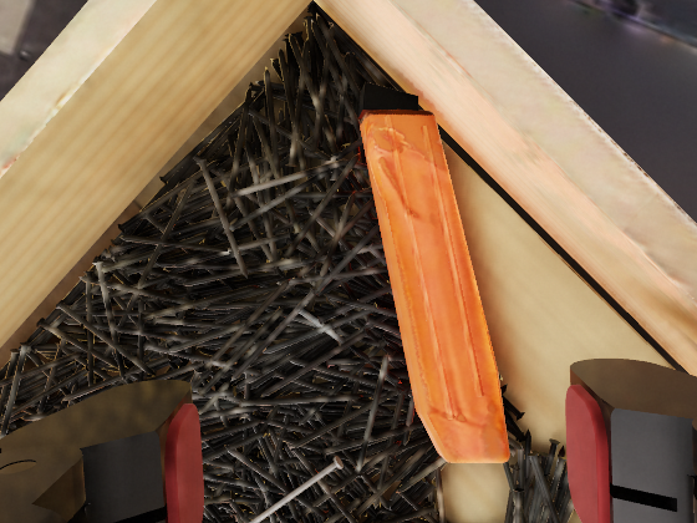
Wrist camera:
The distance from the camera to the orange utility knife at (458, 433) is 19.6 cm.
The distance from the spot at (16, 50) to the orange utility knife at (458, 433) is 25.8 cm.
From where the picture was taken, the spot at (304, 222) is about 22.1 cm away.
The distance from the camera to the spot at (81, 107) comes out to 14.4 cm.
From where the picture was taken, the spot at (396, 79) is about 22.1 cm away.
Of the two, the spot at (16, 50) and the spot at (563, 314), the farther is the spot at (16, 50).
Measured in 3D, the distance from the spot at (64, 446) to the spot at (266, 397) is 11.6 cm.
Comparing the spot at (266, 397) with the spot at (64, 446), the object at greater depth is the spot at (266, 397).
